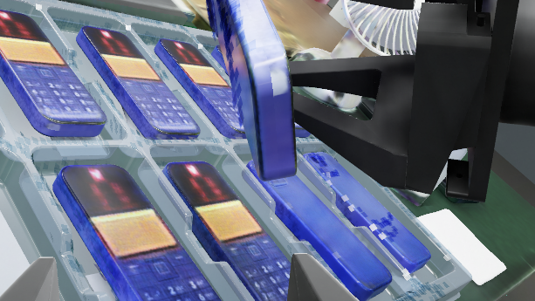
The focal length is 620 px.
Q: how much left or right till im lined up with the blue phone seen at column 20, row 41
I need it in m. A rough figure will do.
A: From here, 0.10 m to the left.
Q: Determine if the end effector, advanced 0.7 m along its pointing direction, would still be short of the blue phone seen at column 20, row 41.
A: No
Q: Camera view: the point at column 347, row 273 left or right of the gripper?
A: Right, as far as I can tell.
Q: how far left or right do the fingers have to go to be in line with the point at column 526, row 29
I need it in m. A rough figure will do.
A: 0.11 m to the right or so.
Q: Along the approach vector, what's the offset from the TCP to the point at column 526, row 29? I need it in m. A rough figure will do.
A: The point at column 526, row 29 is 0.09 m ahead.
